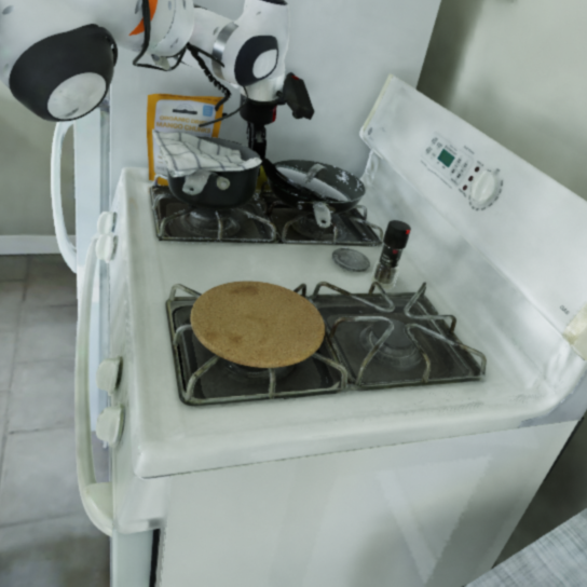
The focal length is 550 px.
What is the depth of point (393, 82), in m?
1.201
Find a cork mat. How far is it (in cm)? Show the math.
Position in the image: (233, 325)
Edges: (191, 316), (324, 332)
Apparent size = sqrt((324 - 191)^2 + (332 - 316)^2) = 134 px
True size: about 17.8 cm
Depth = focal length * true size / apparent size = 550 * 17.8 / 134 = 73.1 cm
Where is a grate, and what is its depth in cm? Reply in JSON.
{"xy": [359, 378], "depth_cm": 73.0}
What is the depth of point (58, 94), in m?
0.574
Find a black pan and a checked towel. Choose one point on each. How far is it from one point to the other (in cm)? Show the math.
Black pan: pixel (243, 185), depth: about 99.4 cm
Checked towel: pixel (186, 146), depth: about 96.5 cm
Offset in the image plane: about 11.5 cm
Depth offset = 99.4 - 96.5 = 2.9 cm
Straight-line distance = sqrt(offset in the image plane^2 + depth offset^2) = sqrt(11.5^2 + 2.9^2) = 11.9 cm
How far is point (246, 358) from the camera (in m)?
0.668
